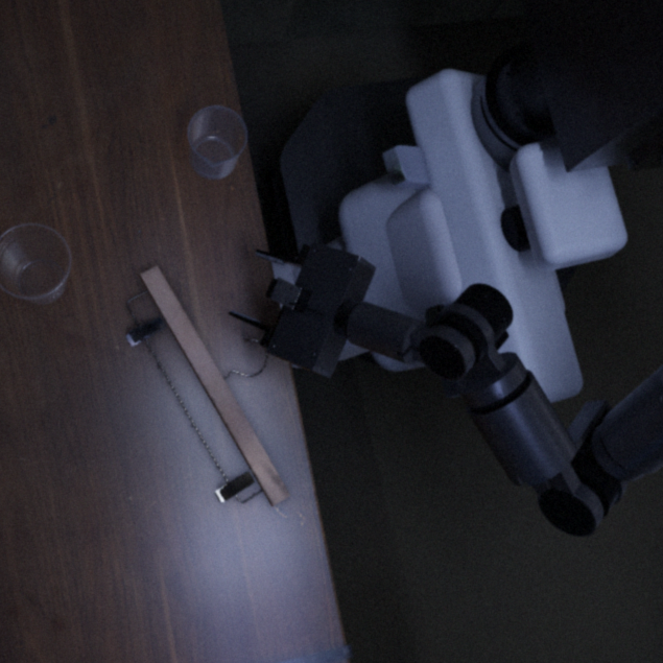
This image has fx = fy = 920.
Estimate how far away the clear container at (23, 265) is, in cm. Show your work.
Actual span ≈ 9.4 cm
Edge pixels: (18, 298), (43, 224)
Span in pixels = √((43 - 18)² + (298 - 224)²) = 78 px
Distance = focal length × actual span / span in pixels = 920 × 9.4 / 78 = 110.9 cm
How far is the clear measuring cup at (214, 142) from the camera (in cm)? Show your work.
Actual span ≈ 7.4 cm
Edge pixels: (189, 142), (246, 142)
Span in pixels = 246 - 189 = 57 px
Distance = focal length × actual span / span in pixels = 920 × 7.4 / 57 = 119.4 cm
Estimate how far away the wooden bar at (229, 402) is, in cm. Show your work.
Actual span ≈ 35.5 cm
Edge pixels: (152, 267), (284, 498)
Span in pixels = √((284 - 152)² + (498 - 267)²) = 266 px
Distance = focal length × actual span / span in pixels = 920 × 35.5 / 266 = 122.8 cm
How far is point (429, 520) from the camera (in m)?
2.136
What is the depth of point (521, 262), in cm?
136.4
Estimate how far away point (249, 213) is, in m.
1.293
